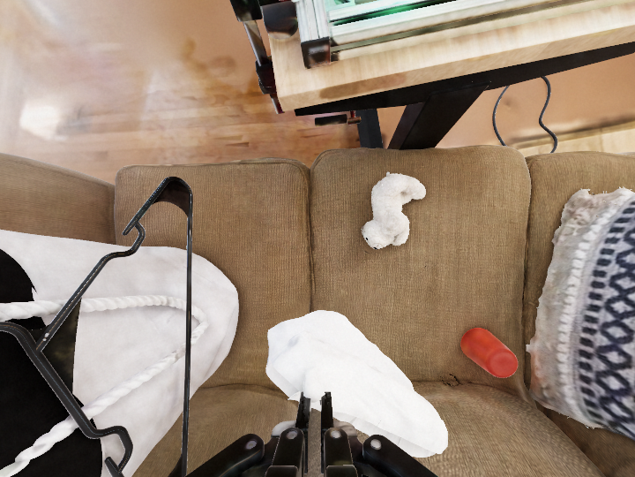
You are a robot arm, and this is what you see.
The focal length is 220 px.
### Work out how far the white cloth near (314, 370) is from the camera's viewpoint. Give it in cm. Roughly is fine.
15

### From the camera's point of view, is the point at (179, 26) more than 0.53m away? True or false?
true

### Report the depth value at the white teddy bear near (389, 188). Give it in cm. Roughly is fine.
46

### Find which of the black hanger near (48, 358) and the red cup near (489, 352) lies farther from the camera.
red cup

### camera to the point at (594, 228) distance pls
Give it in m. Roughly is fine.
0.42

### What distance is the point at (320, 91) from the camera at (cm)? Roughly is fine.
33

